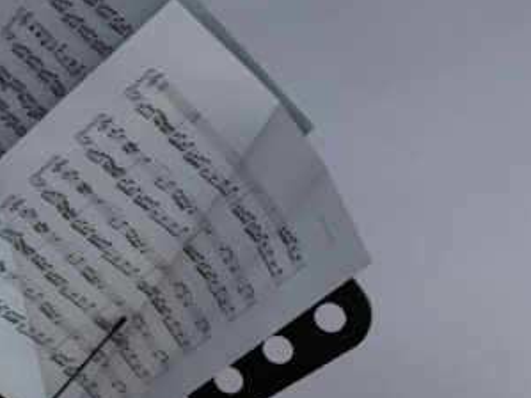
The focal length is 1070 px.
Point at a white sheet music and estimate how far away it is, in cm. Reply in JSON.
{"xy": [68, 226], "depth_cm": 71.6}
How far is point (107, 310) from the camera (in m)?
0.74
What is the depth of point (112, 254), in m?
0.72
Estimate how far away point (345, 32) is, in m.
1.01
